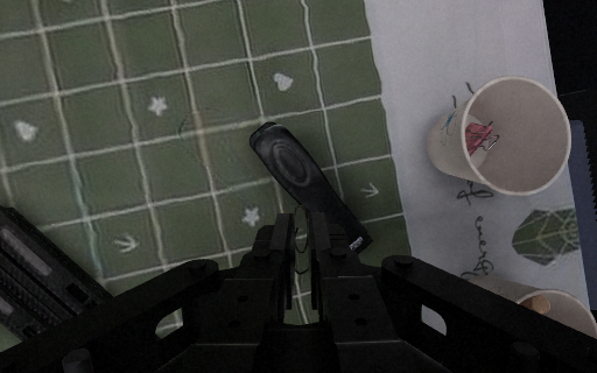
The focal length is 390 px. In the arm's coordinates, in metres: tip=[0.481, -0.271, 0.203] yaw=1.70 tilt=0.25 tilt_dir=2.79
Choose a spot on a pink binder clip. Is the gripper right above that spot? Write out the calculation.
Pink binder clip: pixel (473, 138)
Going straight down, the gripper lands at: (279, 202)
Error right in the picture ≈ 0.156 m
Error up in the picture ≈ 0.047 m
Picture right, in the arm's axes = (cos(yaw), sin(yaw)) = (cos(1.70), sin(1.70)) = (-0.129, 0.992)
Picture up, in the arm's axes = (-sin(yaw), cos(yaw)) = (-0.992, -0.129)
Move = error right × picture right + error up × picture up = 0.156 × (-0.129, 0.992) + 0.047 × (-0.992, -0.129) = (-0.067, 0.149) m
New position = tip + move = (0.481, -0.271) + (-0.067, 0.149) = (0.414, -0.122) m
Distance to move = √((-0.067)² + 0.149²) = 0.163 m
Lined up (within 0.02 m)? 0.163 ≥ 0.02, so no
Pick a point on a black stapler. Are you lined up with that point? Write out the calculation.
Black stapler: pixel (306, 184)
Going straight down, the gripper lands at: (279, 202)
Error right in the picture ≈ 0.015 m
Error up in the picture ≈ 0.016 m
Picture right, in the arm's axes = (cos(yaw), sin(yaw)) = (cos(1.70), sin(1.70)) = (-0.129, 0.992)
Picture up, in the arm's axes = (-sin(yaw), cos(yaw)) = (-0.992, -0.129)
Move = error right × picture right + error up × picture up = 0.015 × (-0.129, 0.992) + 0.016 × (-0.992, -0.129) = (-0.018, 0.013) m
New position = tip + move = (0.481, -0.271) + (-0.018, 0.013) = (0.463, -0.258) m
Distance to move = √((-0.018)² + 0.013²) = 0.022 m
Lined up (within 0.02 m)? 0.022 ≥ 0.02, so no
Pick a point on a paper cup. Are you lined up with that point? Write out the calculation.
Paper cup: pixel (542, 134)
Going straight down, the gripper lands at: (279, 202)
Error right in the picture ≈ 0.181 m
Error up in the picture ≈ 0.046 m
Picture right, in the arm's axes = (cos(yaw), sin(yaw)) = (cos(1.70), sin(1.70)) = (-0.129, 0.992)
Picture up, in the arm's axes = (-sin(yaw), cos(yaw)) = (-0.992, -0.129)
Move = error right × picture right + error up × picture up = 0.181 × (-0.129, 0.992) + 0.046 × (-0.992, -0.129) = (-0.069, 0.174) m
New position = tip + move = (0.481, -0.271) + (-0.069, 0.174) = (0.412, -0.097) m
Distance to move = √((-0.069)² + 0.174²) = 0.187 m
Lined up (within 0.02 m)? 0.187 ≥ 0.02, so no
